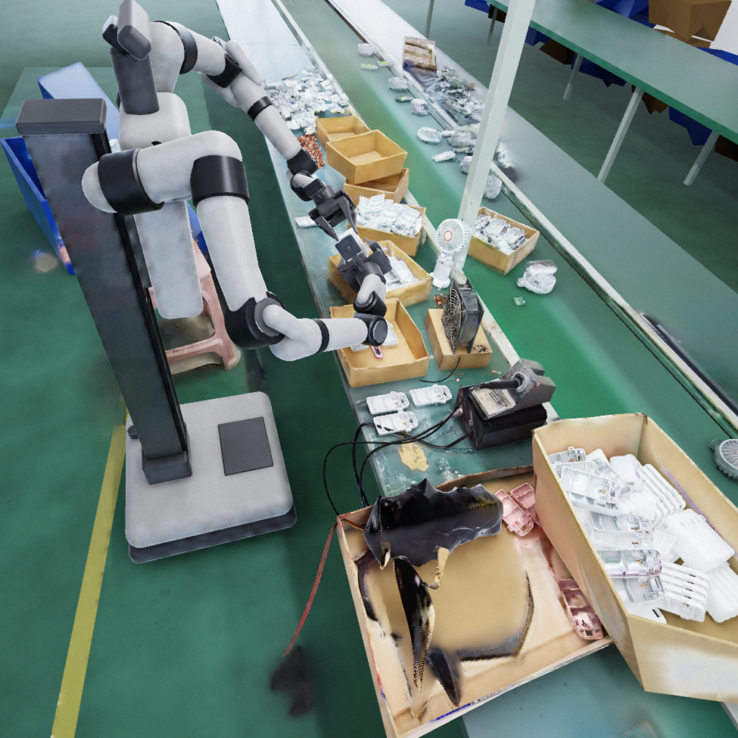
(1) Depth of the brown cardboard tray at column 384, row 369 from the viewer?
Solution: Around 1.106 metres.
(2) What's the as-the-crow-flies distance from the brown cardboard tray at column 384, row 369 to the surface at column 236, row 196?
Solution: Around 0.478 metres.
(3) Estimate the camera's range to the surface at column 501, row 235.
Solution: Around 1.583 metres.
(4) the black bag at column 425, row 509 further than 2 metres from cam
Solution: No.
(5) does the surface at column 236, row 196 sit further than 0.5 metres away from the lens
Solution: Yes.
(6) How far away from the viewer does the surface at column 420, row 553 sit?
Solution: Around 0.827 metres.
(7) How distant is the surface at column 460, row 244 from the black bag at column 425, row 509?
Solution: Around 0.741 metres.
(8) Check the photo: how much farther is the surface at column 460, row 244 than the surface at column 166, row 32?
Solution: Around 0.395 metres.
